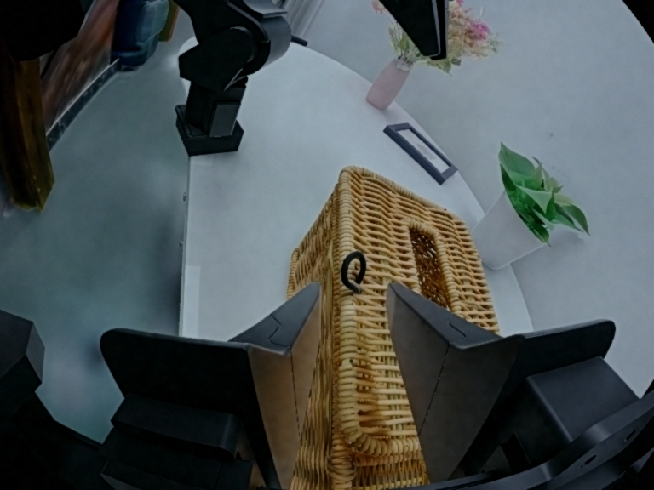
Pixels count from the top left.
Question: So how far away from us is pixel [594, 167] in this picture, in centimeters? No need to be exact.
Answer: About 34 cm.

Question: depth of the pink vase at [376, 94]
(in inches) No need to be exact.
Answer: About 23 in.

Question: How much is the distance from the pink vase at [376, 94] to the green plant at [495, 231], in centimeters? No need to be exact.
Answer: About 39 cm.

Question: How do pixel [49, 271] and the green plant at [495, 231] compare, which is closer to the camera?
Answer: The green plant at [495, 231].

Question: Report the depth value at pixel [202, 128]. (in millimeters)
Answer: About 258 mm.

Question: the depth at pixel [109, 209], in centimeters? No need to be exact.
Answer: About 94 cm.

